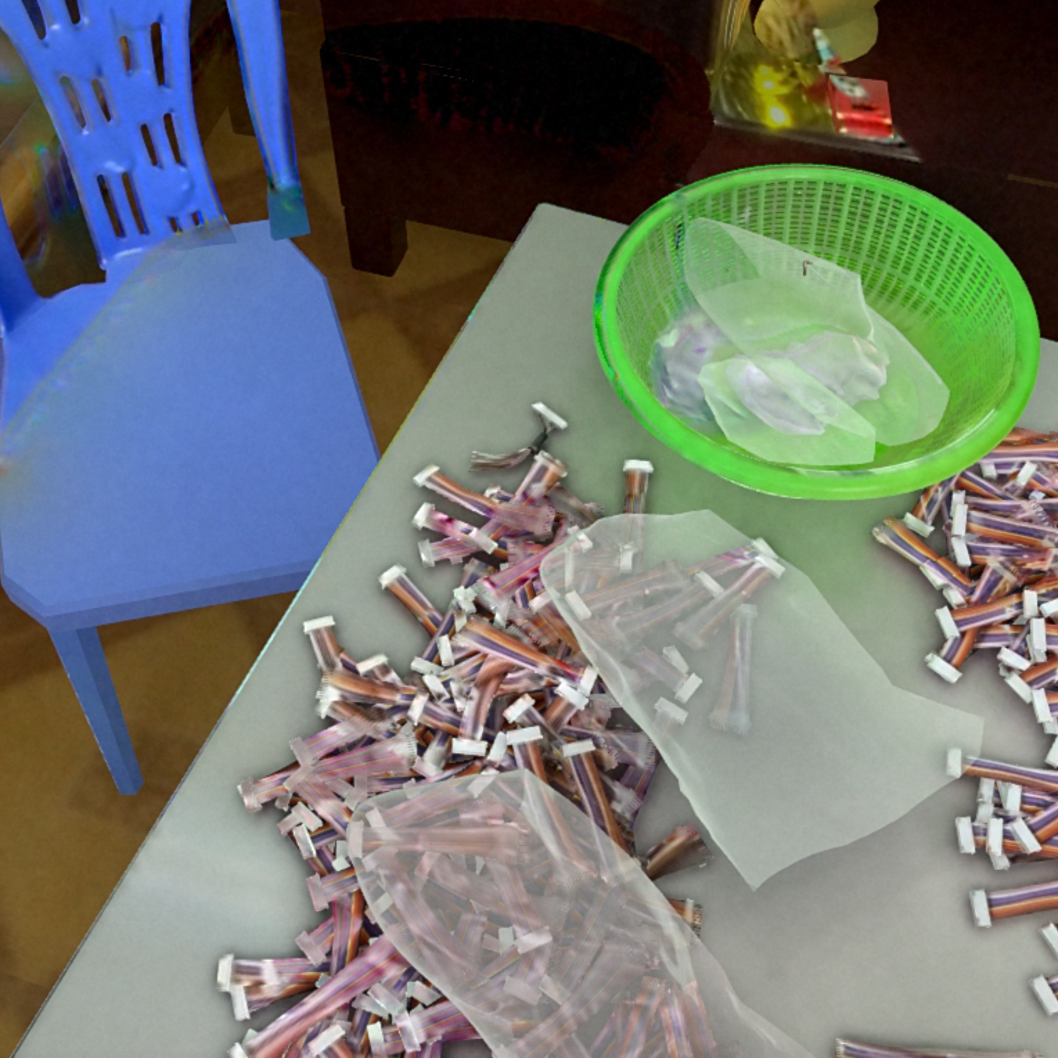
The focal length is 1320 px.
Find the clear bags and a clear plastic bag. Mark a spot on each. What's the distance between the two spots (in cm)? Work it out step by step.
Clear bags: pixel (742, 281), depth ≈ 97.3 cm
Clear plastic bag: pixel (724, 652), depth ≈ 84.5 cm
Difference across the image ≈ 26.3 cm
Depth difference = 97.3 - 84.5 = 12.8 cm
Total distance = √(difference across the image² + depth difference²) = √(26.3² + 12.8²) = 29.2 cm
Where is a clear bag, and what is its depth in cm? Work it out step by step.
Location: (434, 866)
Edge pixels: (479, 1033), (646, 875)
Span in pixels = √((646 - 479)² + (1033 - 875)²) = 230 px
True span ≈ 12.8 cm
Distance = focal length · true span / span in pixels = 1320 · 12.8 / 230 = 73.5 cm
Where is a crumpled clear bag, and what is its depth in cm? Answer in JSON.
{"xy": [745, 393], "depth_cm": 96.3}
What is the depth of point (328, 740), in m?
0.87
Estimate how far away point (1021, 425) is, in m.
1.02
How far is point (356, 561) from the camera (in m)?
0.97
